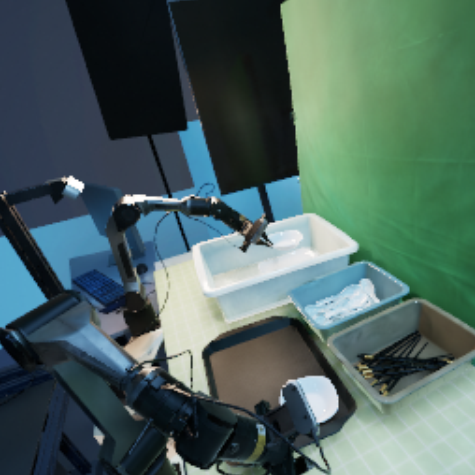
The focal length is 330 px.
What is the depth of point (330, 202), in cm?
123.3
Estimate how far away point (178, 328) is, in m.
1.09
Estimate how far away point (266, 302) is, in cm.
107.6
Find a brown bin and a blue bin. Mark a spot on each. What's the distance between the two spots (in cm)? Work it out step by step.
Brown bin: pixel (434, 320), depth ≈ 83.7 cm
Blue bin: pixel (354, 275), depth ≈ 107.8 cm
Offset across the image ≈ 19.7 cm
Depth offset = 107.8 - 83.7 = 24.1 cm
Total distance = √(offset across the image² + depth offset²) = √(19.7² + 24.1²) = 31.1 cm
